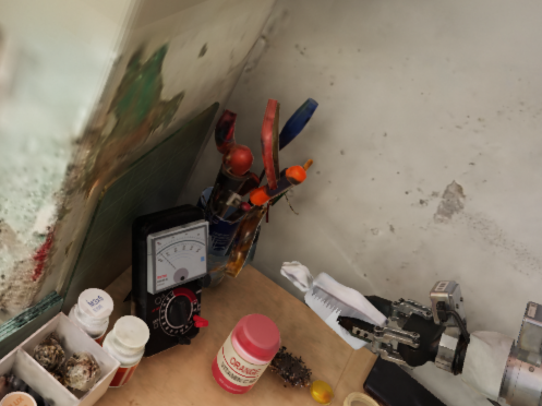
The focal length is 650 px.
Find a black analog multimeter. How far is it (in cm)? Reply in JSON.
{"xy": [164, 258], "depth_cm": 80.8}
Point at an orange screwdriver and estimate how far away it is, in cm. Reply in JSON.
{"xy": [261, 196], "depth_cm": 86.5}
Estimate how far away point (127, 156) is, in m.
0.719
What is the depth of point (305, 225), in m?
1.006
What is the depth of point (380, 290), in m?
0.989
